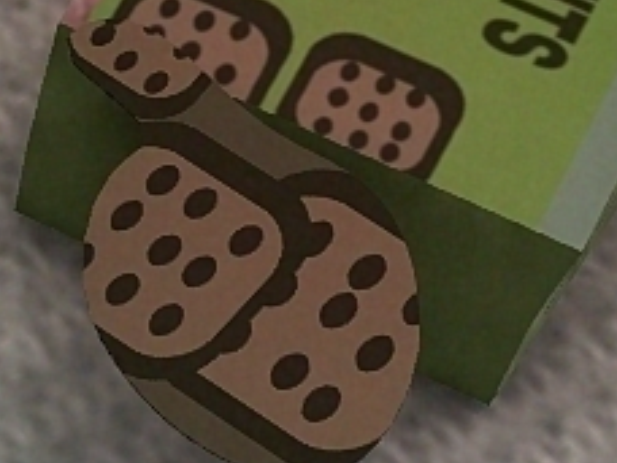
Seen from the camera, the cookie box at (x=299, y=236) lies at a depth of 47.4 cm.
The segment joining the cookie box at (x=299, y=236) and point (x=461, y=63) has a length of 3.4 cm.
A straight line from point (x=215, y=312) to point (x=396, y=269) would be 2.3 cm long.
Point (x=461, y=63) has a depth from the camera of 48.9 cm.
